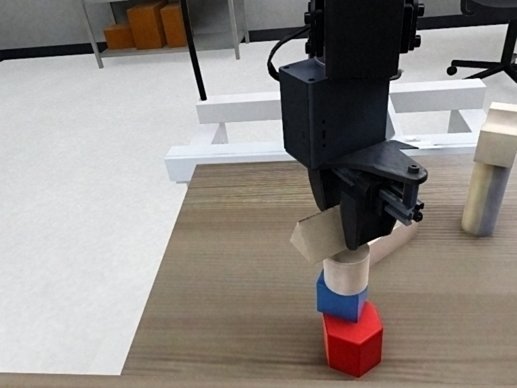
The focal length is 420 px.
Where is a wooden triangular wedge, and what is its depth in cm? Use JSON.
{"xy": [326, 234], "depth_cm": 24.8}
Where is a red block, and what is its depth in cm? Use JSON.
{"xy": [349, 339], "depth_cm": 28.7}
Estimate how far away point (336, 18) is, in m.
0.164
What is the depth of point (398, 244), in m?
0.407
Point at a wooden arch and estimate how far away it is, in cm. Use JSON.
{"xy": [501, 118], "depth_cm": 36.8}
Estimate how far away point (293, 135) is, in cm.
21.2
